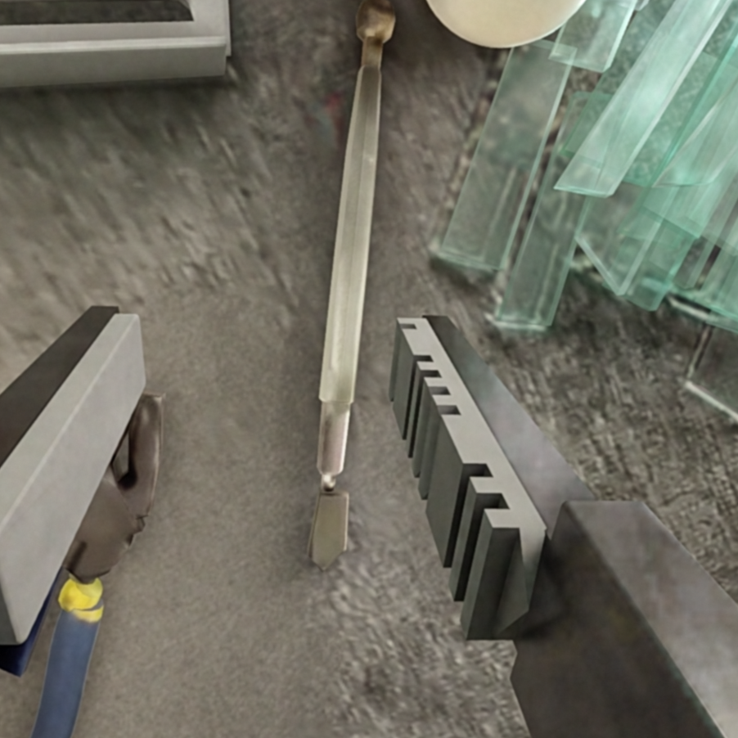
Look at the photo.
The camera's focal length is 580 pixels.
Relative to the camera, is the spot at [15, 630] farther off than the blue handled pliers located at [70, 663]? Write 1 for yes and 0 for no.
0
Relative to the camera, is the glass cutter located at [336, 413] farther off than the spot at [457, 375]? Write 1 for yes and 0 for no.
1
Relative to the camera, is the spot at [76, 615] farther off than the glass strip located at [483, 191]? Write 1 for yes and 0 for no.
0
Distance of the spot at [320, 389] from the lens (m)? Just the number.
0.193
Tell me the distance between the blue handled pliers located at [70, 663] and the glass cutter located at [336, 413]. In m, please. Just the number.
0.116
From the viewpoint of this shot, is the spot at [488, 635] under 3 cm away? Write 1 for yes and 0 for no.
0
